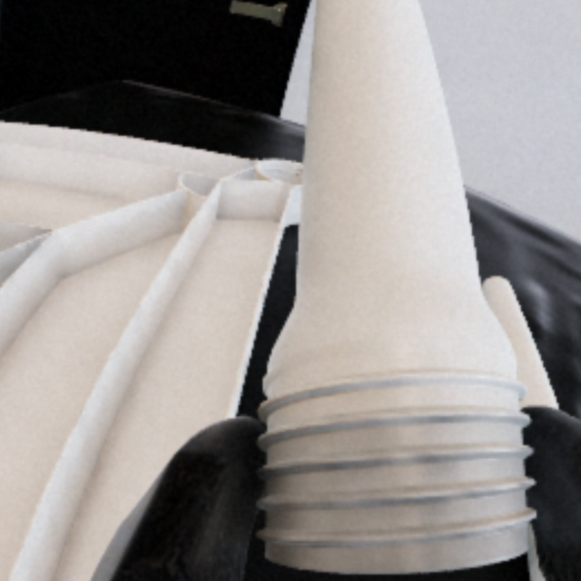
Prompt: Based on this photo, what's the distance between the white table leg at (x=381, y=257) and the surface at (x=34, y=359)? Answer in cm. Format: JSON
Response: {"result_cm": 21.1}

Prompt: From the camera's point of view, which is nearer: the surface at (x=292, y=419) or the surface at (x=65, y=21)? Format: JSON
Response: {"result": "surface at (x=292, y=419)"}

Prompt: In terms of distance from the camera, does the surface at (x=297, y=72) exceed the white table leg at (x=381, y=257)? Format: JSON
Response: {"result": true}

Prompt: Let me know the depth of the surface at (x=299, y=5). Answer in cm. Format: JSON
Response: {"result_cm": 68.1}

Prompt: closer to camera: the surface at (x=34, y=359) or the surface at (x=508, y=372)? Format: JSON
Response: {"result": "surface at (x=508, y=372)"}

